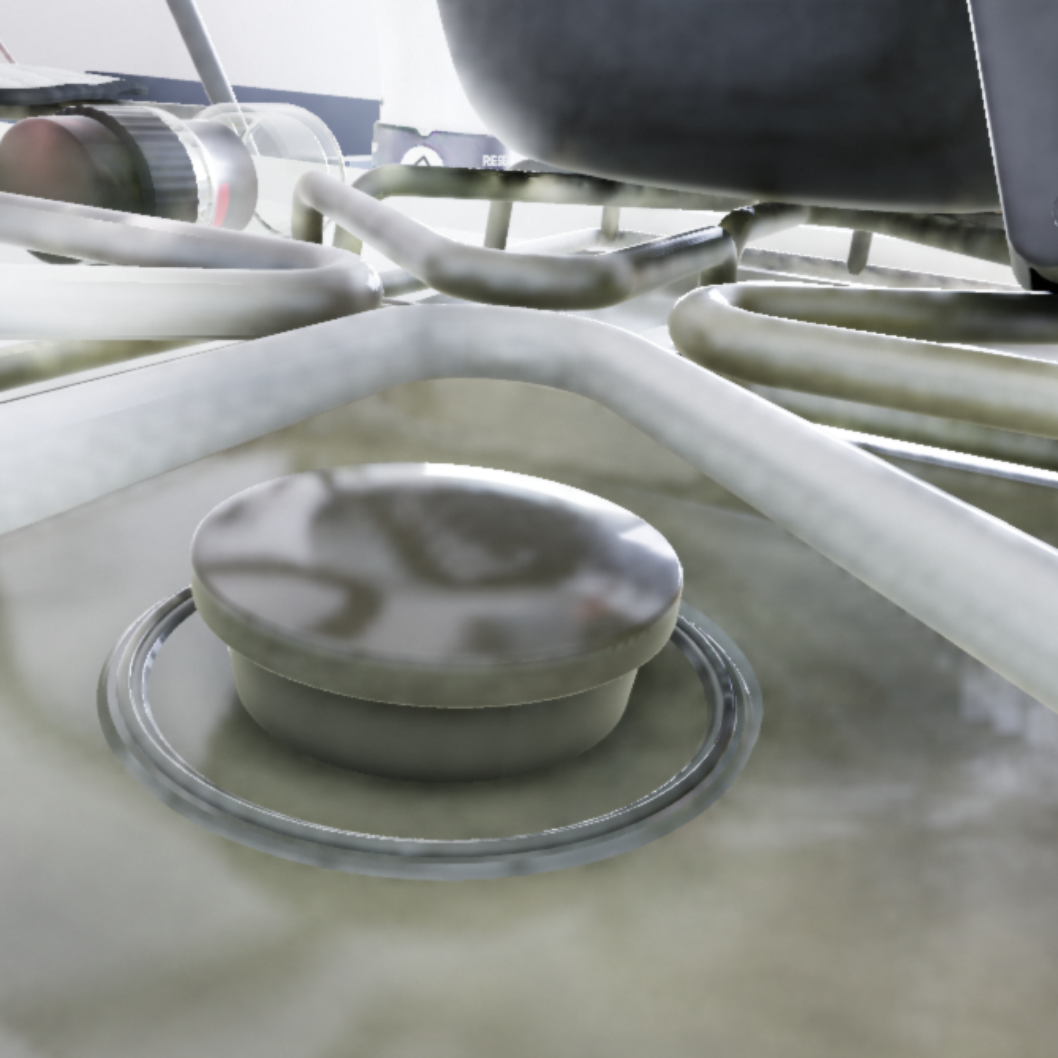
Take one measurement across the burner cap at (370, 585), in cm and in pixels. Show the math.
True size ≈ 5.9 cm
Opposite edges: (191, 585), (682, 585)
Apparent size = 682 − 191 = 491 px
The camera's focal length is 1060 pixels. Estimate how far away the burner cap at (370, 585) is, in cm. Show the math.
Depth = focal length × true size ÷ apparent size = 1060 × 5.9 ÷ 491 = 12.7 cm
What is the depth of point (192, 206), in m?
0.305
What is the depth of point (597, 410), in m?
0.234
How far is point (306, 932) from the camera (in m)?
0.100
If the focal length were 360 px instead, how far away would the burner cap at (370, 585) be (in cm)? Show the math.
Depth = focal length × true size ÷ apparent size = 360 × 5.9 ÷ 491 = 4.3 cm
